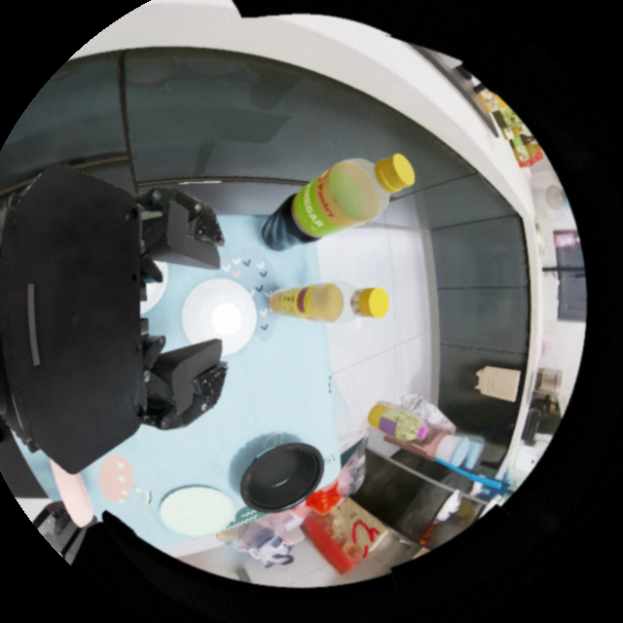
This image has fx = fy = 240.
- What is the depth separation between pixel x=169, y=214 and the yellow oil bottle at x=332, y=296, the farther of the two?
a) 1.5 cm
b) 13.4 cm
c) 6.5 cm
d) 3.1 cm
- b) 13.4 cm
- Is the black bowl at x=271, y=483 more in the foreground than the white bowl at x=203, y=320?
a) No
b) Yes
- a) No
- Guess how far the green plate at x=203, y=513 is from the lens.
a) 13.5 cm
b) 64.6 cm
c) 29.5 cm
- c) 29.5 cm
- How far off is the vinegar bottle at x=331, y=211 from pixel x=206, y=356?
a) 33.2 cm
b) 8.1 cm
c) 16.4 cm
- c) 16.4 cm
